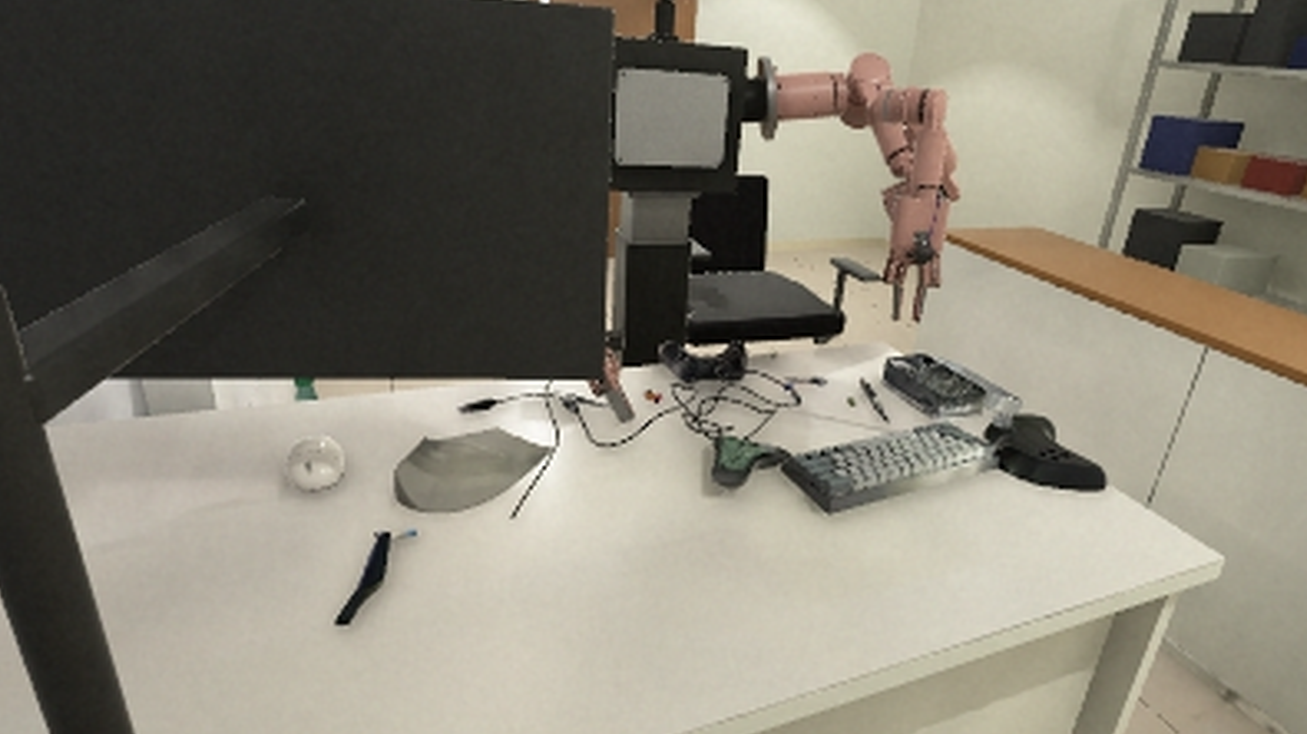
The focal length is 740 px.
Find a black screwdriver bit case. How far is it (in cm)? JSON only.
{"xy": [938, 388], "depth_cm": 118.8}
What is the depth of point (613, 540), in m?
0.832
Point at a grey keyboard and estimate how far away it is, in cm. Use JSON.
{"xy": [845, 471], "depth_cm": 94.4}
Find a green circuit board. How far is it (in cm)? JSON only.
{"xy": [749, 454], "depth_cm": 97.6}
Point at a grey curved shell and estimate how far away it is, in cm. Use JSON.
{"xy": [474, 467], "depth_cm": 93.6}
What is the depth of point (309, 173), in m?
0.688
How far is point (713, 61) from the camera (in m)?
1.400
